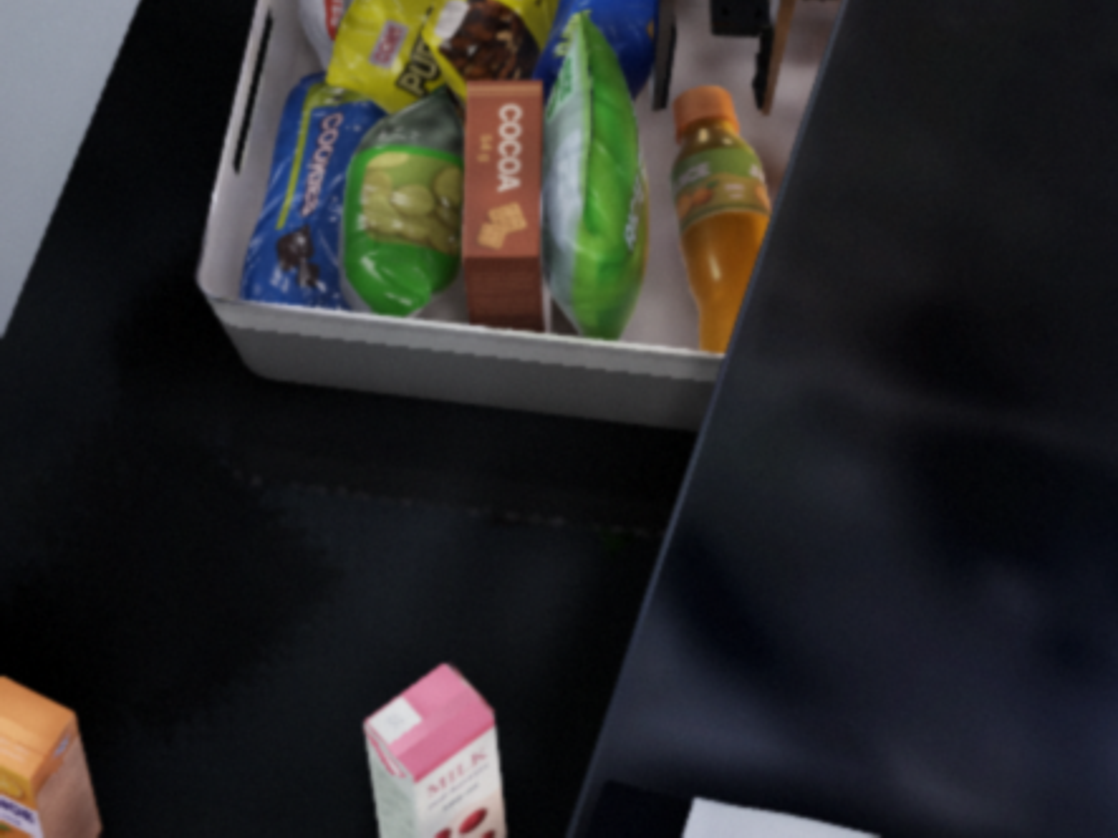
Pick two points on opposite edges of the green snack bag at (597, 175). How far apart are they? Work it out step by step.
Actual size ≈ 4.8 cm
Edge pixels: (543, 175), (645, 175)
Apparent size = 645 - 543 = 102 px
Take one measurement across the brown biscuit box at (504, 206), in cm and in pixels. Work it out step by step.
Actual size ≈ 3.6 cm
Edge pixels: (464, 208), (542, 206)
Apparent size = √((542 - 464)² + (208 - 206)²) = 78 px
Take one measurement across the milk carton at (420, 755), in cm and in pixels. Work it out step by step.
Actual size ≈ 5.7 cm
Edge pixels: (368, 761), (496, 748)
Apparent size = √((496 - 368)² + (761 - 748)²) = 129 px
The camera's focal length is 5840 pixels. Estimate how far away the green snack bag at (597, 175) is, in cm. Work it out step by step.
Depth = focal length · actual size / apparent size = 5840 · 4.8 / 102 = 274.8 cm
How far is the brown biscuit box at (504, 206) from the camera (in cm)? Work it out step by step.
Depth = focal length · actual size / apparent size = 5840 · 3.6 / 78 = 269.5 cm
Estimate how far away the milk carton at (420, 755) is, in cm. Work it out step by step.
Depth = focal length · actual size / apparent size = 5840 · 5.7 / 129 = 258.0 cm
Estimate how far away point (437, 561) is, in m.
2.73
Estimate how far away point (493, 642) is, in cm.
270.9
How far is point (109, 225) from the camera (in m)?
2.83
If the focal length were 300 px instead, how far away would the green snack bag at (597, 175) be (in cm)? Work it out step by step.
Depth = focal length · actual size / apparent size = 300 · 4.8 / 102 = 14.1 cm
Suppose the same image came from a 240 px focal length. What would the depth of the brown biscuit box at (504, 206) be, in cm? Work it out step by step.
Depth = focal length · actual size / apparent size = 240 · 3.6 / 78 = 11.1 cm
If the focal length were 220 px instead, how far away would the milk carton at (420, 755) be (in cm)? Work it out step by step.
Depth = focal length · actual size / apparent size = 220 · 5.7 / 129 = 9.7 cm
